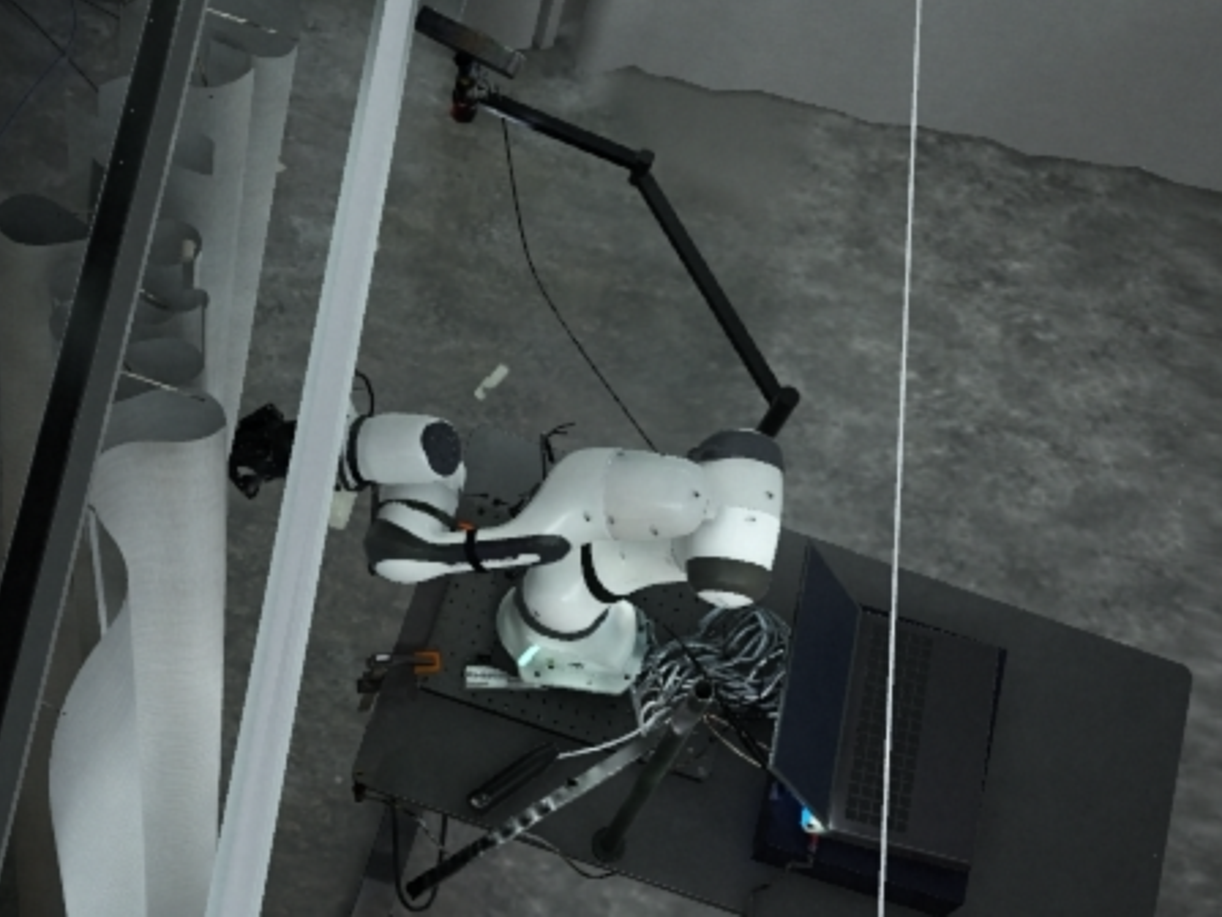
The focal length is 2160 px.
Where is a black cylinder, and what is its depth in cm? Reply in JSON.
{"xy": [495, 784], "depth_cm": 308.7}
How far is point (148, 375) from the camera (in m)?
1.69
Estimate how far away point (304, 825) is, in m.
4.01
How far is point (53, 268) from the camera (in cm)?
175.4
